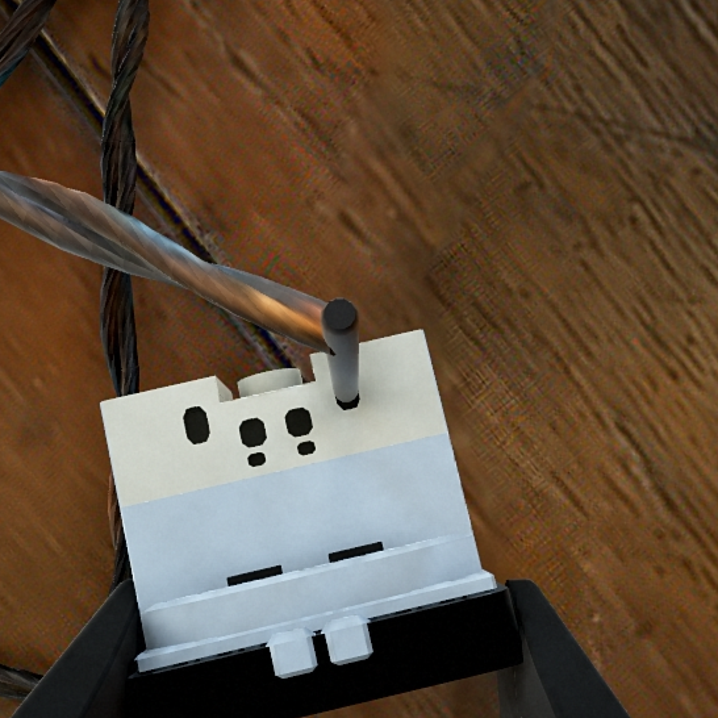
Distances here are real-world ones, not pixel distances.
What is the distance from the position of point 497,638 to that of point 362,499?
0.02 m

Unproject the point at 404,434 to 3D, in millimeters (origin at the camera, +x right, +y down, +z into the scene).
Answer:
(5, 8, 99)

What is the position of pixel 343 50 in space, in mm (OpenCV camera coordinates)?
(-3, -55, 163)

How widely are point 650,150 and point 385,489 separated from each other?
9.7 centimetres

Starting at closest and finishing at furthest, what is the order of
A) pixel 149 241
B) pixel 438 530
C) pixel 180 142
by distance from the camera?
pixel 149 241 < pixel 438 530 < pixel 180 142

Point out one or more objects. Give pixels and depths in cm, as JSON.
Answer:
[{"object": "dark twisted cable", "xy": [153, 255], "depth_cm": 7.2}]

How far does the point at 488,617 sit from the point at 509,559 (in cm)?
7.3

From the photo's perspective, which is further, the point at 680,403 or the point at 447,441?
the point at 680,403

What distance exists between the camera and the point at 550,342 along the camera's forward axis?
0.16 m

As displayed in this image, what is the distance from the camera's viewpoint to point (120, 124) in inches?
5.31

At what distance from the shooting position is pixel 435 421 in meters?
0.10

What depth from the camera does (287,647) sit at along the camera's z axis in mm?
91

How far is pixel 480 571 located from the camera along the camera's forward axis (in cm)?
9.7

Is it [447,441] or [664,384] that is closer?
[447,441]

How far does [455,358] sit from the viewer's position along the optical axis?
163mm

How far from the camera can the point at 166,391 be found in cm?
10.0

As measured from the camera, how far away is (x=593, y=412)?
163 millimetres
